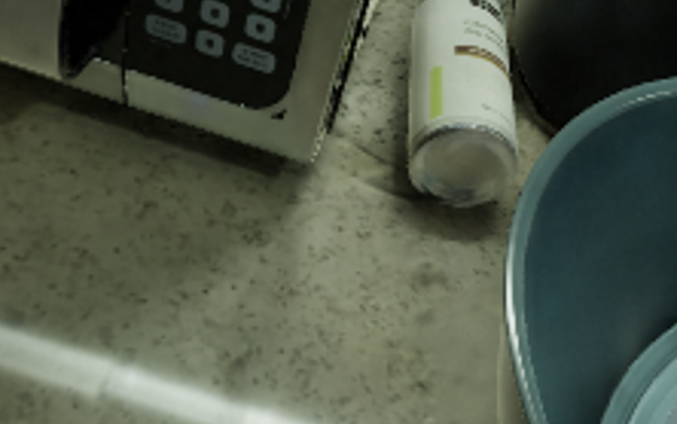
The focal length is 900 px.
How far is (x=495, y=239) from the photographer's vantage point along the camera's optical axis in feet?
1.433

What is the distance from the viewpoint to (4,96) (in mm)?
429

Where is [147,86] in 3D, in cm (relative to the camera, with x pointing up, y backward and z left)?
(5.4, -39.0, 8.2)

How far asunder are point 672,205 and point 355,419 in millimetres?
153

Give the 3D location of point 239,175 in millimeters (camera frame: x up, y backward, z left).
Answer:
(18, -428, 47)

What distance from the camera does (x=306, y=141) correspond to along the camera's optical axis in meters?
0.396

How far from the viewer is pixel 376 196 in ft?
1.439

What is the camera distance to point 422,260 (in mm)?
416

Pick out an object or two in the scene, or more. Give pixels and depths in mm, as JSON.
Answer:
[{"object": "large blue bowl", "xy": [599, 245], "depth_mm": 349}]

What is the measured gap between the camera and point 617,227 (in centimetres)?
35.3

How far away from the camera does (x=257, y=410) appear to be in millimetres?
346

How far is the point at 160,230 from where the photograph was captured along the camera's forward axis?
0.394 metres
